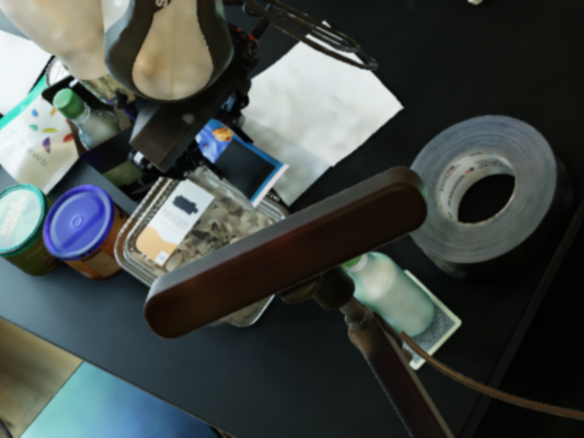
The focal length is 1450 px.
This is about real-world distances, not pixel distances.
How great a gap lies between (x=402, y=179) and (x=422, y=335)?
60.1cm

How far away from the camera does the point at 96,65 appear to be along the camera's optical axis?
4.021 ft

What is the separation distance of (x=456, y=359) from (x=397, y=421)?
0.260 ft

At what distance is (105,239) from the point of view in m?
1.539

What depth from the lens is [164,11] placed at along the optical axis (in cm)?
107.8

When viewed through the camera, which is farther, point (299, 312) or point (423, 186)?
point (299, 312)

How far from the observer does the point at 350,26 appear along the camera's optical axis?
5.200ft

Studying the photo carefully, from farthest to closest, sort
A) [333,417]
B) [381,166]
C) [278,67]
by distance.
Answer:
[278,67] > [381,166] > [333,417]

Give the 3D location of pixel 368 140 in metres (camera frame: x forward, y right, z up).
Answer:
(1.505, 0.080, 0.081)

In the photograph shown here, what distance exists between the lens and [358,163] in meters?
1.498

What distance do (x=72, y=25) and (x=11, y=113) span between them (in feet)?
1.930

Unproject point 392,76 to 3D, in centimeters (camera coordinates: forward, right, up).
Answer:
(152.8, 10.6, 15.1)

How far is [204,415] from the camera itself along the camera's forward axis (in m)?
1.449

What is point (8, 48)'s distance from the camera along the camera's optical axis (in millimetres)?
1819

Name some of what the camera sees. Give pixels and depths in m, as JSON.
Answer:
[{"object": "blue lid", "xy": [76, 237], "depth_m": 1.548}, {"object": "teal-rimmed lid", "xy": [9, 223], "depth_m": 1.602}]

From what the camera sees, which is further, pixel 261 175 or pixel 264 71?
pixel 264 71

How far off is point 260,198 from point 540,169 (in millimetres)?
266

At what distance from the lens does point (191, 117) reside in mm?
1237
